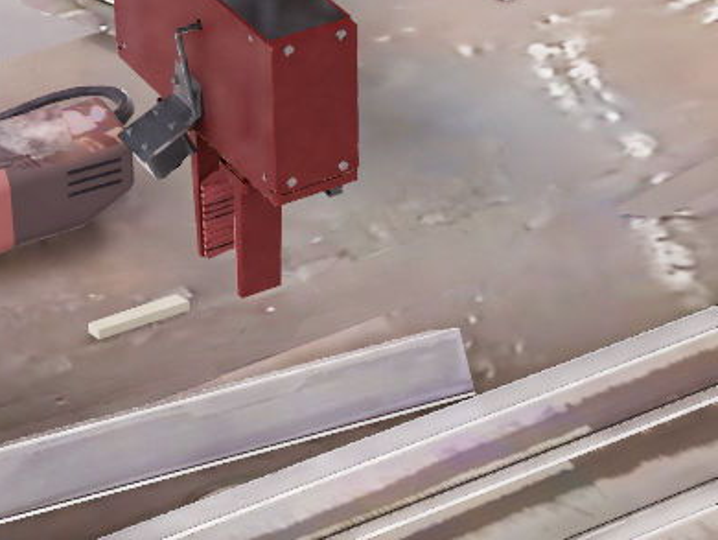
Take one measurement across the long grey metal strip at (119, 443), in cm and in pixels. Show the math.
Actual span ≈ 3.9 cm
Endpoints: (112, 413), (131, 488)
Apparent span = √((131 − 112)² + (488 − 413)²) = 77 px
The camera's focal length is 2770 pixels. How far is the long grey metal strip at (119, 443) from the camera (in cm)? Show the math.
Distance = focal length × actual span / apparent span = 2770 × 3.9 / 77 = 140.3 cm
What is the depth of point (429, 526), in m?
1.253
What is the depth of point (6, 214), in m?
1.442
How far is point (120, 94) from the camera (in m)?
1.503
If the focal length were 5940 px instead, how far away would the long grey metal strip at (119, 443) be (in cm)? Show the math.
Distance = focal length × actual span / apparent span = 5940 × 3.9 / 77 = 300.9 cm
